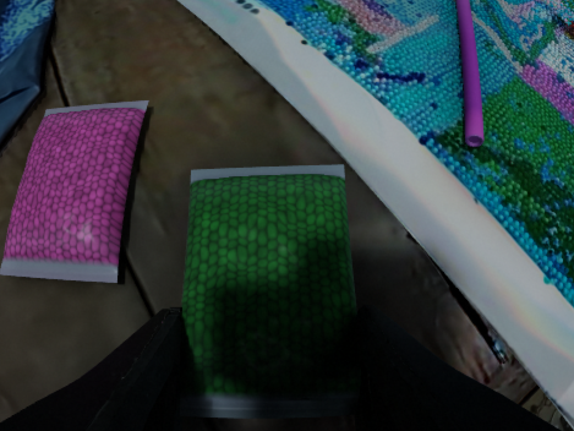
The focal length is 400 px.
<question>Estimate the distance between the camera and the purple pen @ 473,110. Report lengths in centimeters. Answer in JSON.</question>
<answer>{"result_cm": 13.6}</answer>
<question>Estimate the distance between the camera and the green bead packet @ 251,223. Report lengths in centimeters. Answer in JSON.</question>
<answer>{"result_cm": 9.8}</answer>
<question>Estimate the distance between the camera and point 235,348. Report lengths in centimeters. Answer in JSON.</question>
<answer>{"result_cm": 8.4}</answer>
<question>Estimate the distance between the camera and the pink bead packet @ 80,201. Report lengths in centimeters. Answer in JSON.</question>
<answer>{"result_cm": 11.3}</answer>
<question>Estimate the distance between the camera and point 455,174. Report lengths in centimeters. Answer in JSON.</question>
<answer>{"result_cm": 13.4}</answer>
